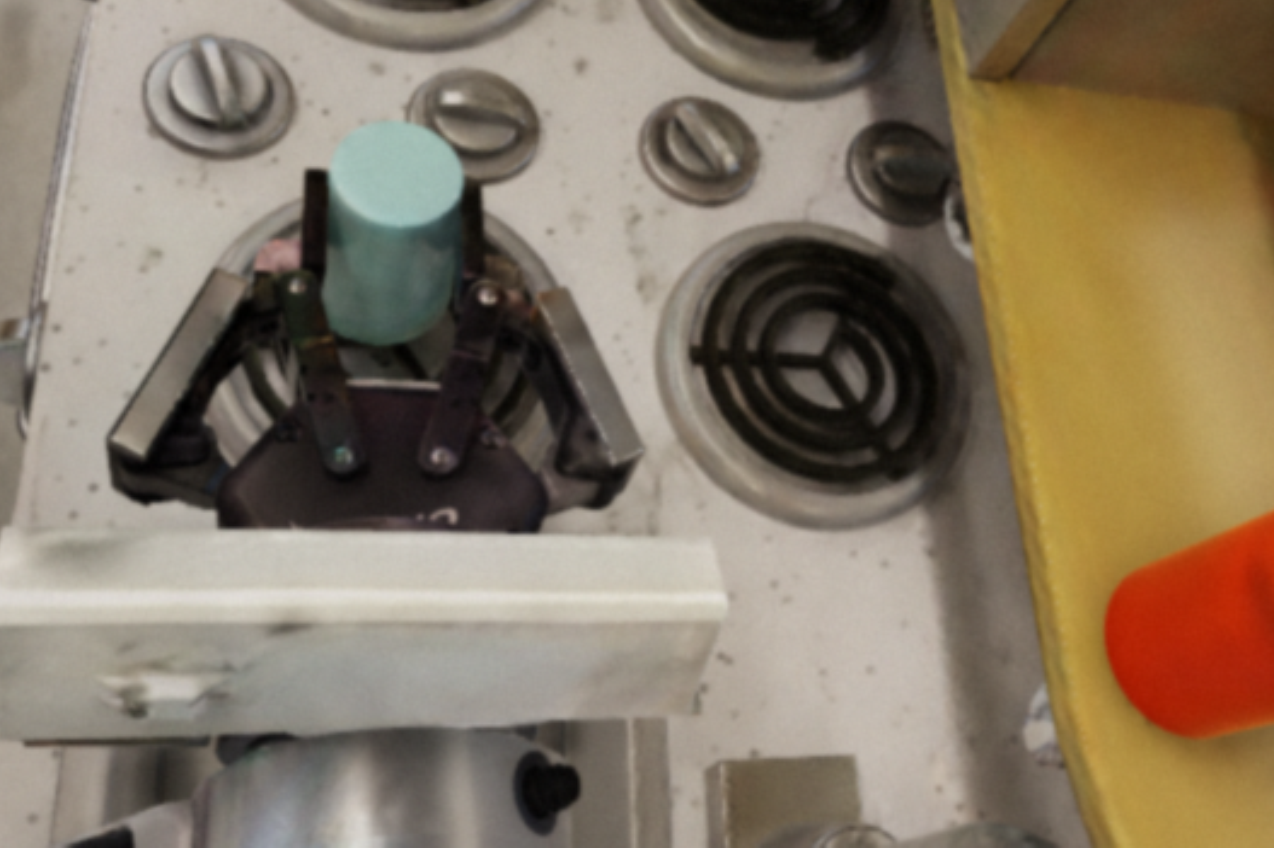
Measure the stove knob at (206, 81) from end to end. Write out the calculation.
True span ~ 3.5 cm
Edge pixels: (174, 63), (260, 112)
Span in the image = sqrt((260 - 174)**2 + (112 - 63)**2) = 99 px
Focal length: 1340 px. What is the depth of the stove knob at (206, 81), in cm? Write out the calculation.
Distance from the camera = focal length * true span / span in the image = 1340 * 3.5 / 99 = 47.4 cm
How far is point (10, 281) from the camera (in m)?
1.009
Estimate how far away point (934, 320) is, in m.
0.568
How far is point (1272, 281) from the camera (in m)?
0.315
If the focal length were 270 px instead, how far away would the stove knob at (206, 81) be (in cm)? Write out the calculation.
Distance from the camera = focal length * true span / span in the image = 270 * 3.5 / 99 = 9.5 cm
